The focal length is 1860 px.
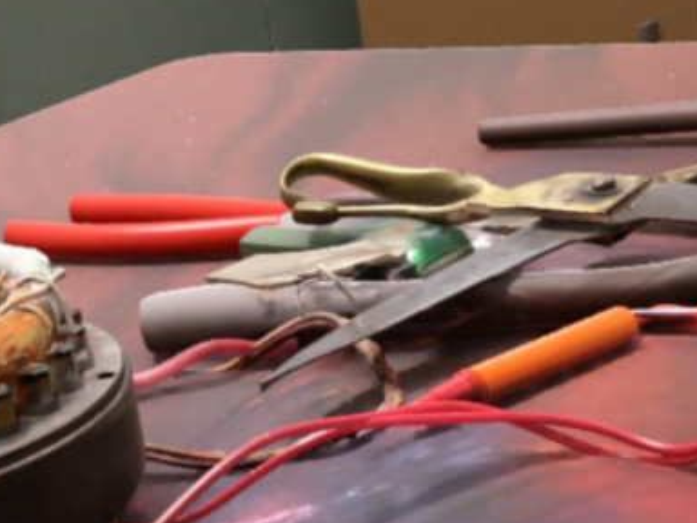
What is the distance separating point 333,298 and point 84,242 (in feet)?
0.473

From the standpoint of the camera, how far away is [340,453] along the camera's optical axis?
458 mm

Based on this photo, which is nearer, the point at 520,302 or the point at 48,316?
the point at 48,316

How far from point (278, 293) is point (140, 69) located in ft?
4.057

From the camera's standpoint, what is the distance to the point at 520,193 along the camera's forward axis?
1.800 ft

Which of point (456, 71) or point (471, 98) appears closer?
point (471, 98)

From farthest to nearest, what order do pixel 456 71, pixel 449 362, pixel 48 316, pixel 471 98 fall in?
1. pixel 456 71
2. pixel 471 98
3. pixel 449 362
4. pixel 48 316

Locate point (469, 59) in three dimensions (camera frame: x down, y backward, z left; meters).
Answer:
(-0.092, -0.864, -0.055)

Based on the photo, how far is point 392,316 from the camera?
49.3cm

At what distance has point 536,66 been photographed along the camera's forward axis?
2.727 ft

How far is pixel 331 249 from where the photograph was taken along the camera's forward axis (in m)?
0.553

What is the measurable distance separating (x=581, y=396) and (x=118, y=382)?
127 millimetres

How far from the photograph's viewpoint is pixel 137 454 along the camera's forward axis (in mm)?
412

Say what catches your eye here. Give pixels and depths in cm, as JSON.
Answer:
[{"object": "beige scrap", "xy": [274, 273], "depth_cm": 53.4}, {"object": "orange tester probe", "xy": [514, 362], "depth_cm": 47.6}, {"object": "scissors", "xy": [598, 222], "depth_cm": 53.0}, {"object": "partly stripped wire", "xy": [187, 358], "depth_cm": 51.2}, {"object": "red wire", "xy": [267, 436], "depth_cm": 40.4}, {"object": "dark rod", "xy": [621, 120], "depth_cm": 68.4}]

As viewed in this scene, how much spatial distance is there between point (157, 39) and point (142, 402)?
127.3 cm

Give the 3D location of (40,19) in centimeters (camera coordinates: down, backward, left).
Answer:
(-21.2, -162.8, 26.9)

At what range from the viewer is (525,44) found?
1.721 m

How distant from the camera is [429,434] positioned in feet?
1.514
